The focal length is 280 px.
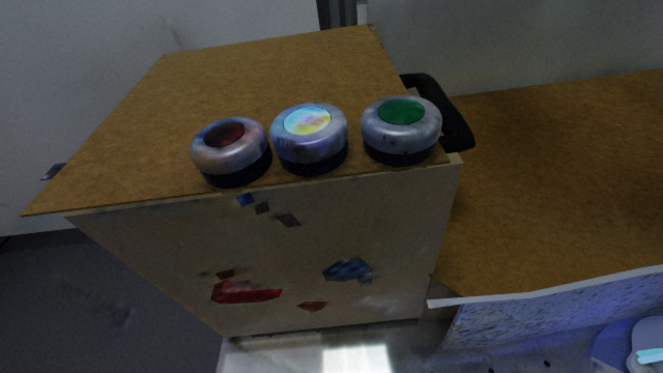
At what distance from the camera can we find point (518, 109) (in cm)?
63.6

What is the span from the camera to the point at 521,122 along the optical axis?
1.977ft

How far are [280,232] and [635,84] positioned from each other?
886 millimetres

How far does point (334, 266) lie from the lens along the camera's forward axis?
369 mm

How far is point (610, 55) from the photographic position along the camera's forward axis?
648 mm

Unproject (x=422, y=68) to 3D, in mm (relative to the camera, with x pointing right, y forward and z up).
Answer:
(210, 642, 272)

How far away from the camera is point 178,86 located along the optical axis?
44.8 cm

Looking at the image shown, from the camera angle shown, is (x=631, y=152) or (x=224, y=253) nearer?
(x=224, y=253)

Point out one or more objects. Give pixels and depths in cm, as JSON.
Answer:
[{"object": "green-topped button", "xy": [381, 133], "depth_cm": 23.3}]

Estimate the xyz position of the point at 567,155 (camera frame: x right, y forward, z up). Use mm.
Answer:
(443, 522, 57)

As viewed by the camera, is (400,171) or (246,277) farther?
(246,277)

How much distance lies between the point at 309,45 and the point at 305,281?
40.3cm

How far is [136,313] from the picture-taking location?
4.825 feet

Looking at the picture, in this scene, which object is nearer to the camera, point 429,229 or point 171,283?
point 429,229

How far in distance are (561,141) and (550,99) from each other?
0.157 metres

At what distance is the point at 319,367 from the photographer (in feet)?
1.677

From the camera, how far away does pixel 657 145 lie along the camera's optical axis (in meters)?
0.513

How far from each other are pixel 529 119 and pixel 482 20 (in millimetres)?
234
